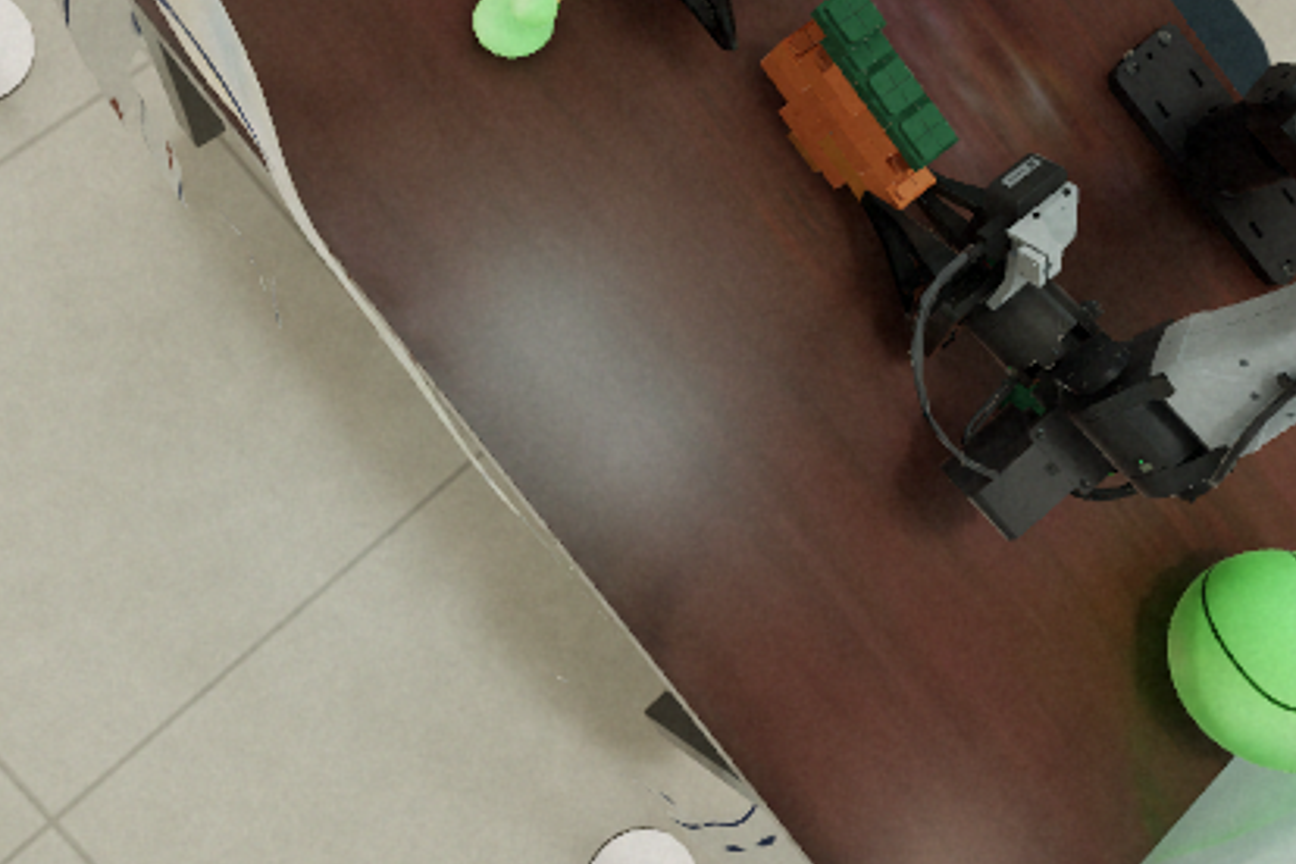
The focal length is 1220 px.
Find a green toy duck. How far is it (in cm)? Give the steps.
Position in the image: (518, 10)
Edges: (479, 3), (552, 28)
Size in the image = sqrt((552 - 479)^2 + (28 - 3)^2) = 77 px
Real size: about 4.6 cm
Distance = focal length * real size / size in the image = 1220 * 4.6 / 77 = 72.9 cm
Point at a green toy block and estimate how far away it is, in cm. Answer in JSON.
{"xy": [853, 20], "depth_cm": 68.5}
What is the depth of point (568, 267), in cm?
75.4
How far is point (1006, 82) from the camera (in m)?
0.854
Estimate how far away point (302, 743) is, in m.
1.363
